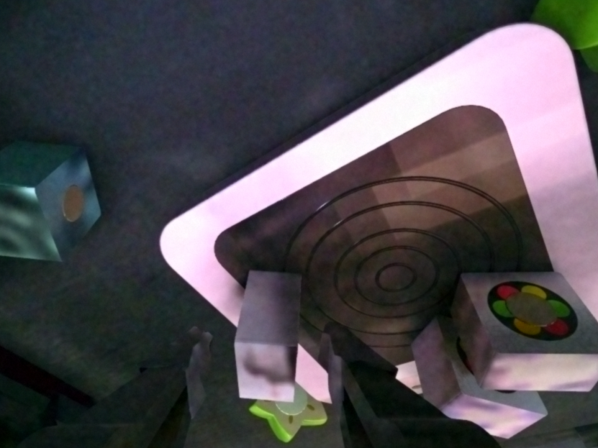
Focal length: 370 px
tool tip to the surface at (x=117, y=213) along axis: 5.5 centimetres.
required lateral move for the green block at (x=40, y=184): Left.
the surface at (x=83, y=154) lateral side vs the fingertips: Left.
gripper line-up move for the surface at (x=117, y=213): Left 7.7 centimetres; up 3.7 centimetres.
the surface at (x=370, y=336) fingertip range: 5.8 centimetres.
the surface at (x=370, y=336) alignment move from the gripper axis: Right 4.9 centimetres; down 1.6 centimetres.
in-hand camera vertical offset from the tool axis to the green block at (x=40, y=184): Up 6.0 centimetres.
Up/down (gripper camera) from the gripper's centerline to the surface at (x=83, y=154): Up.
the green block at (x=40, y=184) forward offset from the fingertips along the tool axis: 1.2 centimetres.
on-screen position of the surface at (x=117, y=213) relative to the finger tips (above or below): Above.
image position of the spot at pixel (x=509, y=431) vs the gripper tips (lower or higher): Lower.
